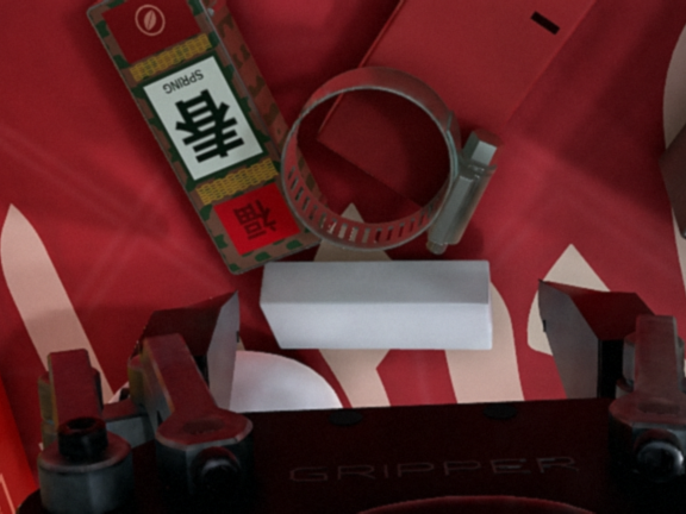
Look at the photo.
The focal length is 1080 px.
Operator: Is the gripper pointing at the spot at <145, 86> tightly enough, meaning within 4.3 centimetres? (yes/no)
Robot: No
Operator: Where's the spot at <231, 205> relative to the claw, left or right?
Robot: left
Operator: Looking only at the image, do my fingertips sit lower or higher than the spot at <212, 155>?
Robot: Lower
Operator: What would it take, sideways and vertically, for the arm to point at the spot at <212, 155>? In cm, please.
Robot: left 3.7; up 3.0
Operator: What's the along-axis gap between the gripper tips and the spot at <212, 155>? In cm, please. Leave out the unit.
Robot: 0.7
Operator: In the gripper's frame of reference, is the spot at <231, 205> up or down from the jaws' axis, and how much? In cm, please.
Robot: up 1.8
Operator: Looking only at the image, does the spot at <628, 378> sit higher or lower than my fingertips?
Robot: Lower
